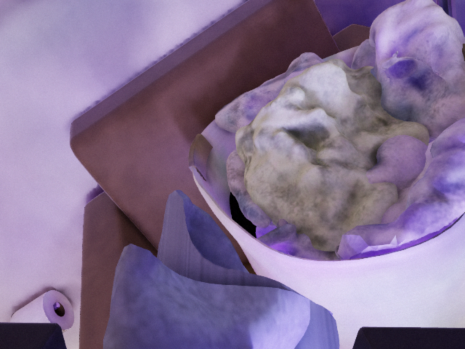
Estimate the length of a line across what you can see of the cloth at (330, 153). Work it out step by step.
Physical size: about 19.2 cm
Edge pixels: (277, 96), (385, 212)
Size in the image = sqrt((385 - 277)^2 + (212 - 96)^2) = 158 px
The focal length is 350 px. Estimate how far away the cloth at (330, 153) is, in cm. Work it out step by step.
Distance = focal length * physical size / size in the image = 350 * 19.2 / 158 = 42.5 cm
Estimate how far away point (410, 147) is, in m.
0.399
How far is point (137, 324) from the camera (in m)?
0.102
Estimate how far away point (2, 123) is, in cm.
73.8
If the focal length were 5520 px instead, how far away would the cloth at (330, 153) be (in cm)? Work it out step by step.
Distance = focal length * physical size / size in the image = 5520 * 19.2 / 158 = 670.8 cm
